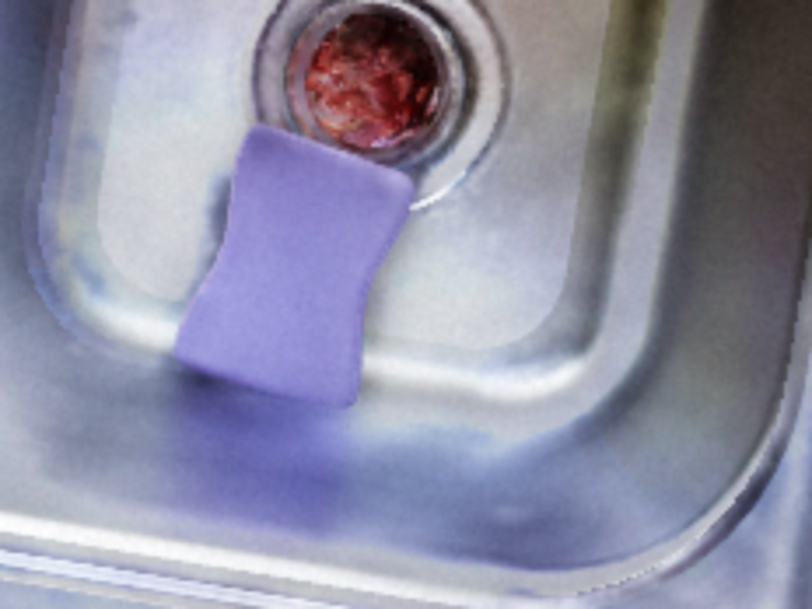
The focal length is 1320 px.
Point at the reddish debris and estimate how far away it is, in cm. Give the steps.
Position in the image: (369, 71)
Edge pixels: (312, 64), (436, 100)
Size in the image = √((436 − 312)² + (100 − 64)²) = 129 px
Real size ≈ 5.6 cm
Distance = focal length × real size ÷ size in the image = 1320 × 5.6 ÷ 129 = 57.3 cm
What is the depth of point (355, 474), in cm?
45.9
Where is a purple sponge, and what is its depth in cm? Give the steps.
Position in the image: (253, 313)
Edge pixels: (257, 391), (338, 151)
Size in the image = √((338 − 257)² + (391 − 151)²) = 253 px
Real size ≈ 10.1 cm
Distance = focal length × real size ÷ size in the image = 1320 × 10.1 ÷ 253 = 52.7 cm
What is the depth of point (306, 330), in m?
0.525
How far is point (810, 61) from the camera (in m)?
0.401
